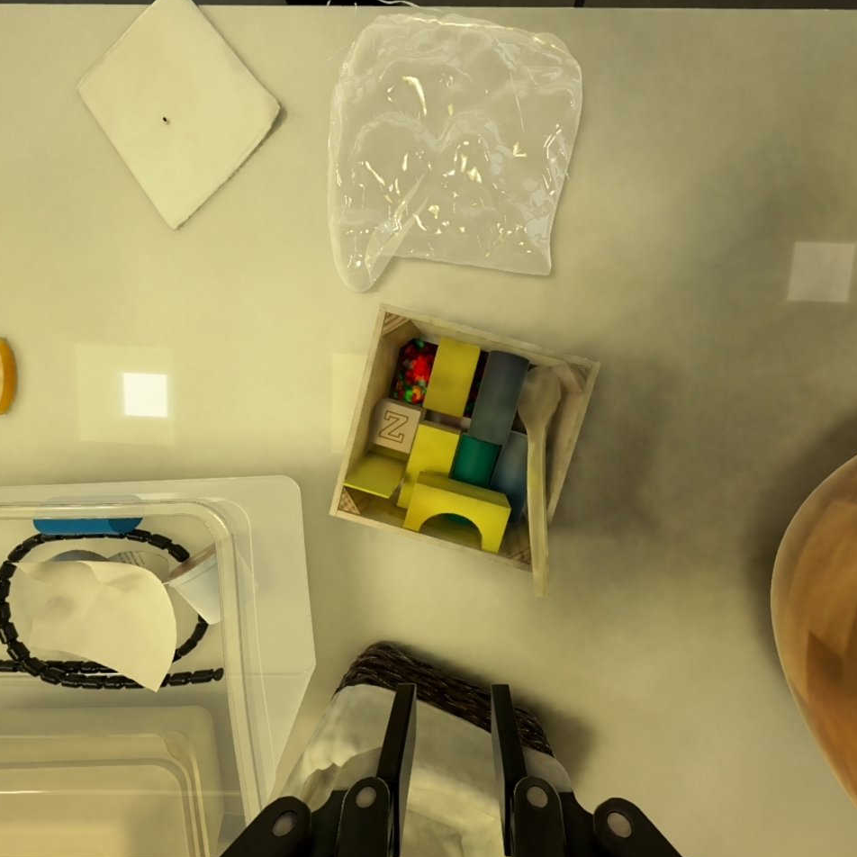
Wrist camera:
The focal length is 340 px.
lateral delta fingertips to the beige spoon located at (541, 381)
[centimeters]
Right by 6.4 cm.
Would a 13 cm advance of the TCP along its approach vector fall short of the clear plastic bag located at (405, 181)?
No.
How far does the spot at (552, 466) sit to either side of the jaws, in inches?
Right by 2.5 in.
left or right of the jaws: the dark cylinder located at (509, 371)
Right.
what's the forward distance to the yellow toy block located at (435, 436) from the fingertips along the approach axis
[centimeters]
Around 9.8 cm.
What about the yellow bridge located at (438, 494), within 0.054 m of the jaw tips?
No.
